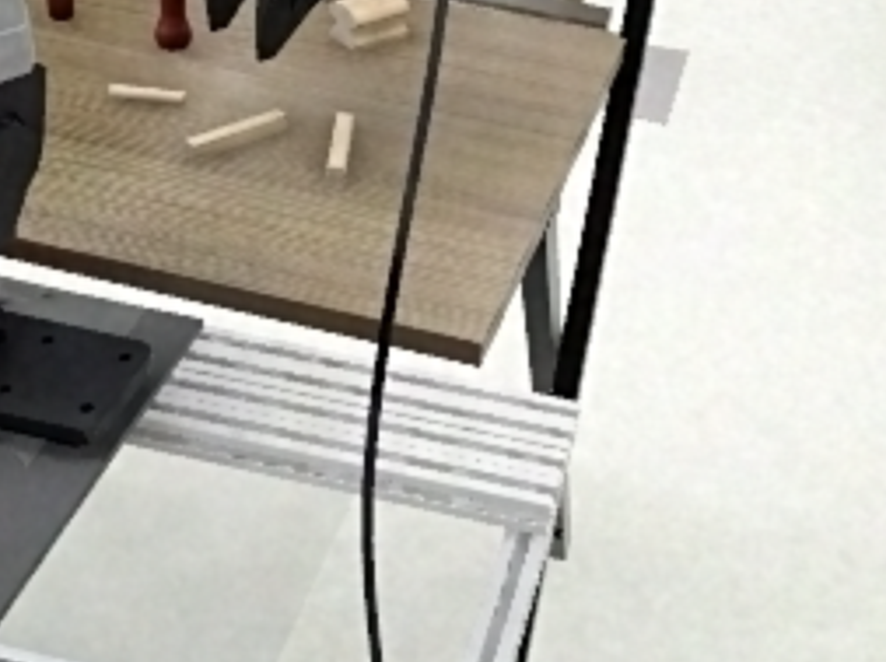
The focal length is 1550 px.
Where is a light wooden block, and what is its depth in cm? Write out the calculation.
Pixel: (376, 22)
Edge pixels: (329, 30), (409, 10)
Apparent size = √((409 − 329)² + (30 − 10)²) = 82 px
Physical size ≈ 5.8 cm
Distance = focal length × physical size / apparent size = 1550 × 5.8 / 82 = 109.6 cm
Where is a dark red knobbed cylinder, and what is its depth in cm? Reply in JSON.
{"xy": [173, 22], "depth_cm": 105.1}
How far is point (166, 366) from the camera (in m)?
0.766
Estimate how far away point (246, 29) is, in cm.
110.1
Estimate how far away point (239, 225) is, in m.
0.885
